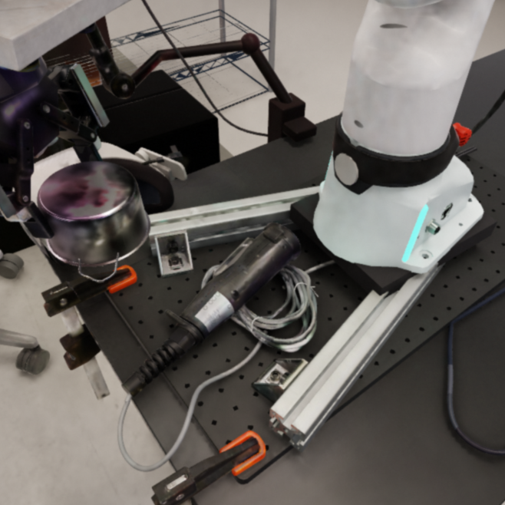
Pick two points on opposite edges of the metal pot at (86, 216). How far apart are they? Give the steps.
Physical size ≈ 7.8 cm
Edge pixels: (54, 234), (142, 204)
Apparent size = √((142 - 54)² + (234 - 204)²) = 93 px
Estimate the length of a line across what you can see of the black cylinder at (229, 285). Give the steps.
Physical size ≈ 23.1 cm
Edge pixels: (134, 371), (290, 231)
Apparent size = √((290 - 134)² + (371 - 231)²) = 210 px
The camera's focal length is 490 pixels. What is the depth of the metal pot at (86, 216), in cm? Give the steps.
Distance = focal length · physical size / apparent size = 490 · 7.8 / 93 = 41.1 cm
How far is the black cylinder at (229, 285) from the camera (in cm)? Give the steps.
Distance = focal length · physical size / apparent size = 490 · 23.1 / 210 = 53.9 cm
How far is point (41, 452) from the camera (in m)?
1.154
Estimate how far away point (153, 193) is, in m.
0.692
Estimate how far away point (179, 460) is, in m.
0.467
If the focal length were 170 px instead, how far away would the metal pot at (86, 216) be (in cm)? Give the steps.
Distance = focal length · physical size / apparent size = 170 · 7.8 / 93 = 14.3 cm
